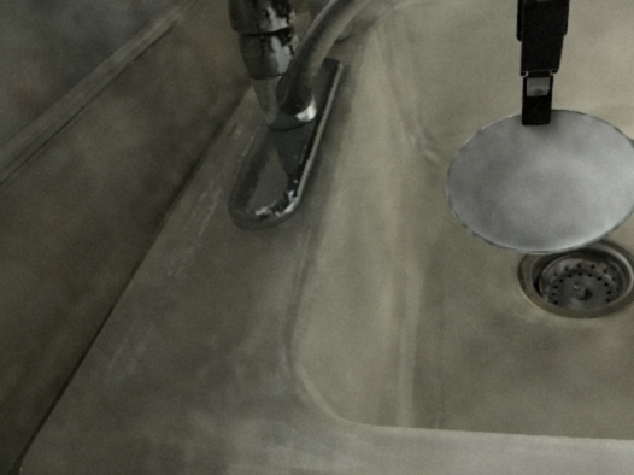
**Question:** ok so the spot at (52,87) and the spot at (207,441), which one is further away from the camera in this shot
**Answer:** The spot at (52,87) is further.

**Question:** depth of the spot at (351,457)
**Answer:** 0.185 m or so.

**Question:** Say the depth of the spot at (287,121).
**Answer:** Close to 0.394 m.

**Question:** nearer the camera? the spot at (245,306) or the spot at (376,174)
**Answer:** The spot at (245,306) is nearer.

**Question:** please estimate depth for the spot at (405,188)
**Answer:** Its depth is about 0.589 m.

